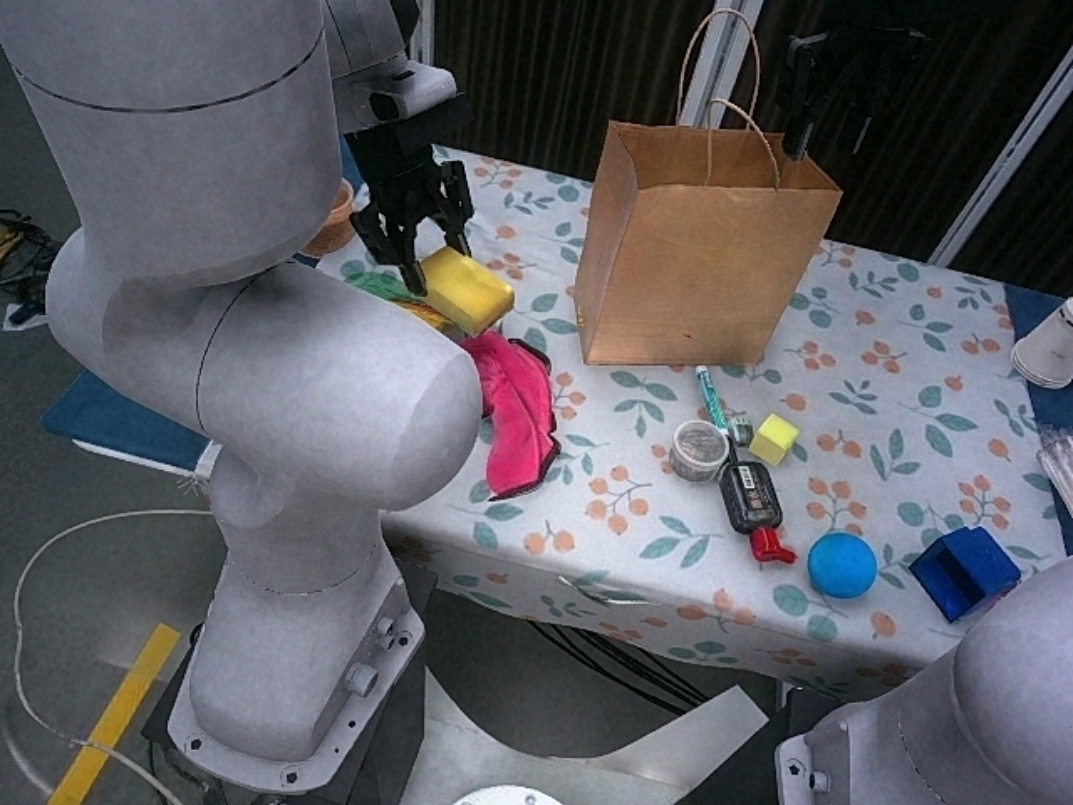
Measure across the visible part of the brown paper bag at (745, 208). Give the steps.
Physical size ≈ 24.0 cm
Edge pixels: (596, 171), (827, 229)
Apparent size = sqrt((827 - 596)^2 + (229 - 171)^2) = 238 px
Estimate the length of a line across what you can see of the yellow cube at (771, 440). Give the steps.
Physical size ≈ 4.7 cm
Edge pixels: (761, 457), (785, 421)
Apparent size = sqrt((785 - 761)^2 + (457 - 421)^2) = 43 px
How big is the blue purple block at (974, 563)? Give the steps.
Physical size ≈ 8.1 cm
Edge pixels: (930, 598), (999, 545)
Apparent size = sqrt((999 - 930)^2 + (598 - 545)^2) = 87 px
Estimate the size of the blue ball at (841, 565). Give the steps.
Physical size ≈ 6.1 cm
Edge pixels: (841, 532), (841, 598)
Apparent size = 598 - 532 = 66 px
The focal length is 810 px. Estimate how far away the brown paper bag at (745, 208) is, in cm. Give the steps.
Depth = focal length * physical size / apparent size = 810 * 24.0 / 238 = 81.7 cm
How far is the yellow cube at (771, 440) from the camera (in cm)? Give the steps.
Depth = focal length * physical size / apparent size = 810 * 4.7 / 43 = 88.5 cm
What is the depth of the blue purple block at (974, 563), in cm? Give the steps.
Depth = focal length * physical size / apparent size = 810 * 8.1 / 87 = 75.4 cm
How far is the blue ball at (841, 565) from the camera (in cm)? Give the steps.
Depth = focal length * physical size / apparent size = 810 * 6.1 / 66 = 74.9 cm
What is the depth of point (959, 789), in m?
0.513
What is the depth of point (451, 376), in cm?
40.6
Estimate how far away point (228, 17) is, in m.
0.254
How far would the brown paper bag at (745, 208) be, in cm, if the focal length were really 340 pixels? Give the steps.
Depth = focal length * physical size / apparent size = 340 * 24.0 / 238 = 34.3 cm
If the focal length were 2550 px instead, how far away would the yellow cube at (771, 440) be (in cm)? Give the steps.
Depth = focal length * physical size / apparent size = 2550 * 4.7 / 43 = 278.7 cm
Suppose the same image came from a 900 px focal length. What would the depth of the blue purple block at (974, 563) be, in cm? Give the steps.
Depth = focal length * physical size / apparent size = 900 * 8.1 / 87 = 83.8 cm
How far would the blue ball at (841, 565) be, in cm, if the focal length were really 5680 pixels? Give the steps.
Depth = focal length * physical size / apparent size = 5680 * 6.1 / 66 = 525.0 cm
